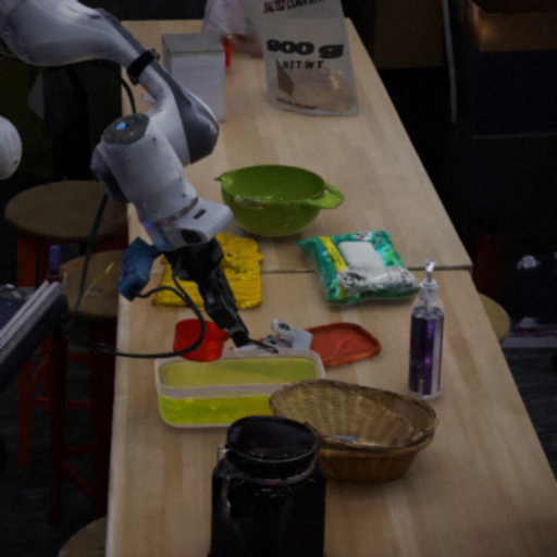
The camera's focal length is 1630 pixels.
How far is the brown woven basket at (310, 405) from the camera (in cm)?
217.0
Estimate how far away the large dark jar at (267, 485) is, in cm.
193.9
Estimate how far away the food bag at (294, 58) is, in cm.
376.6
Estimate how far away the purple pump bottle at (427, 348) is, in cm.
239.4
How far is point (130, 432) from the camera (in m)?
2.281
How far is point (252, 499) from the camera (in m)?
1.884
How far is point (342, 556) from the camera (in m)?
2.005
